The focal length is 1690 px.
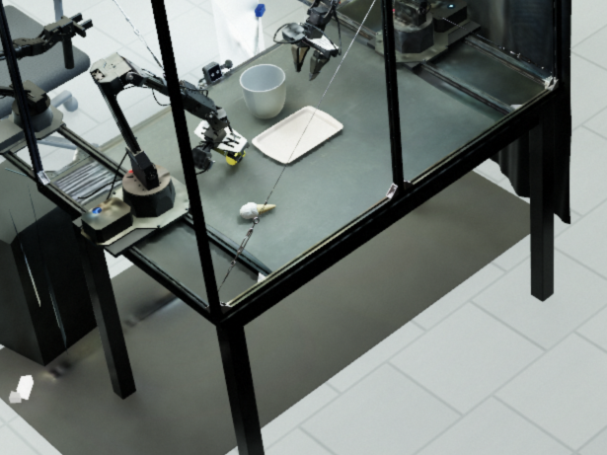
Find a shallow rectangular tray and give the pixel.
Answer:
[275, 136]

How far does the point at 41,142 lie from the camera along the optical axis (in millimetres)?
5695

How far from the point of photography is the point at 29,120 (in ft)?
14.19

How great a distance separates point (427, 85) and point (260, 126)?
0.48m

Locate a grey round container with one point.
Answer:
(261, 92)

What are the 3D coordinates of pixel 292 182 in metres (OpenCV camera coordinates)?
(-0.028, -0.118, 4.374)

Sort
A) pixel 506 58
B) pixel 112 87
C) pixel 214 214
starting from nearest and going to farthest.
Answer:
pixel 112 87, pixel 214 214, pixel 506 58

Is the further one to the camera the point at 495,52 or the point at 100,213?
the point at 495,52

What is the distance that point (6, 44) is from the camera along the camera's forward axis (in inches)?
163.70

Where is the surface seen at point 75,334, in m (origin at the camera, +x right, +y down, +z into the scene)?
(-0.685, 0.320, 5.067)

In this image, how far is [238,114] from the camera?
4.61m

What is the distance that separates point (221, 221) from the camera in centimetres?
428.3

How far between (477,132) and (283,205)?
56.5 centimetres

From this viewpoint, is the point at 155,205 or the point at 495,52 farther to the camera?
the point at 495,52

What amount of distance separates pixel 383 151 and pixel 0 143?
1.03 m

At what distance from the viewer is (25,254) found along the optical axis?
475.9cm

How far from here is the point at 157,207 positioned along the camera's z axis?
167.43 inches

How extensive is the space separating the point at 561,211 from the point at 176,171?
46.32 inches

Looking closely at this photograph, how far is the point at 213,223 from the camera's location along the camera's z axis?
428.0cm
